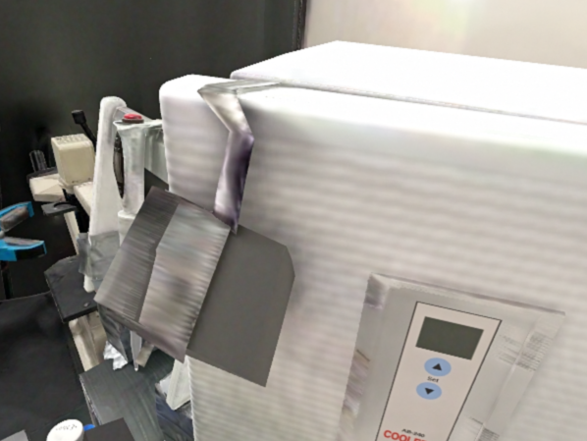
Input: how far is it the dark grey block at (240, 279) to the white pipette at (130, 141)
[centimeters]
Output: 32 cm
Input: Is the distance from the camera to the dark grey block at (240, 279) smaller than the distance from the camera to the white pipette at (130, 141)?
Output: Yes
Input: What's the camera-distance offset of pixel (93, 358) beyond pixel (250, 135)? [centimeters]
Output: 62 cm
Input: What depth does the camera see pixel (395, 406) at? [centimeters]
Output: 24 cm
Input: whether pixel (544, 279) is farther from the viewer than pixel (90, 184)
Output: No
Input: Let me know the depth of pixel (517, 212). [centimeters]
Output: 16 cm
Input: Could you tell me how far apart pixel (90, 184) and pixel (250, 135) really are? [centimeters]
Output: 58 cm
